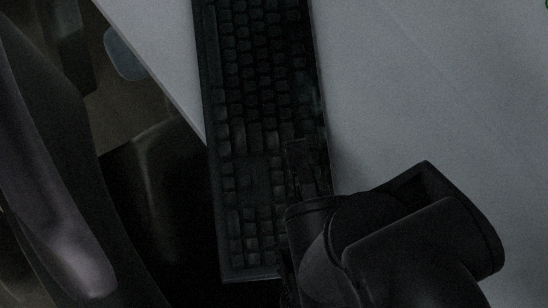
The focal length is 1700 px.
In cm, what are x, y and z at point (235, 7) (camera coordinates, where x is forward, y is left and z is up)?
(215.5, 4.9, 18.6)

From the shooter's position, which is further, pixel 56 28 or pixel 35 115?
pixel 56 28

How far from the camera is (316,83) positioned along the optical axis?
2.11 m

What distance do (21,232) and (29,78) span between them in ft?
0.91

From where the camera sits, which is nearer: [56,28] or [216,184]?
[216,184]

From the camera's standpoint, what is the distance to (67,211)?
1.65 metres

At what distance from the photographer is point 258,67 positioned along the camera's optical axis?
2117mm

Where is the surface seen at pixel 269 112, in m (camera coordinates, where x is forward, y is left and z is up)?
(2.091, 0.005, 0.051)

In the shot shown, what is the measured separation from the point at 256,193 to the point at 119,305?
0.27m

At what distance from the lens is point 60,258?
1669mm

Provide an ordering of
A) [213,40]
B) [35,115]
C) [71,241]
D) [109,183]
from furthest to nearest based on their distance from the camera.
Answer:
[109,183] → [213,40] → [35,115] → [71,241]

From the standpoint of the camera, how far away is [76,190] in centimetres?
199.4

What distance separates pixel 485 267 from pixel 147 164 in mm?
1040

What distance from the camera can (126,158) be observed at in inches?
94.49

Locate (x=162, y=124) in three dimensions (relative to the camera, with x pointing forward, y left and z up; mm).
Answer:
(2432, 160, 42)

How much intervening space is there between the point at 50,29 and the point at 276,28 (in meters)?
0.74

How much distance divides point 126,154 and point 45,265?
643mm

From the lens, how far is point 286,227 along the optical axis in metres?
1.69

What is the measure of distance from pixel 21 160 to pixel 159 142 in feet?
2.51

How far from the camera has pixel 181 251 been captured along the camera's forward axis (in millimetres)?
2342

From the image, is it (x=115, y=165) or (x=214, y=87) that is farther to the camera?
(x=115, y=165)

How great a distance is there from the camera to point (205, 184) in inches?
93.96

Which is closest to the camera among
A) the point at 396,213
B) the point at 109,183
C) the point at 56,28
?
the point at 396,213
